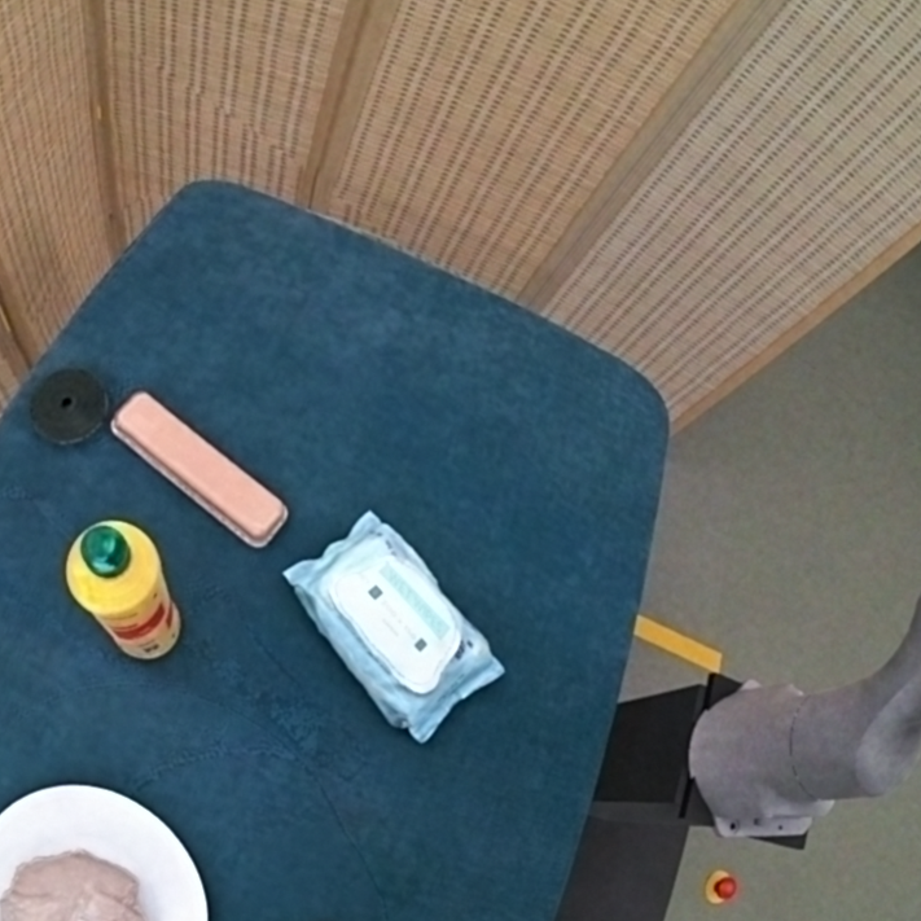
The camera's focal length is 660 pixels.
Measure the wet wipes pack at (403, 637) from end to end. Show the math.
Real span ≈ 18.1 cm
Endpoints: (333, 544), (454, 703)
Span in the image = √((454 − 333)² + (703 − 544)²) = 200 px
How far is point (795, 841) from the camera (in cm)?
63.6
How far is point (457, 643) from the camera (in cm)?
55.6
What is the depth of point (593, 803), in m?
0.810
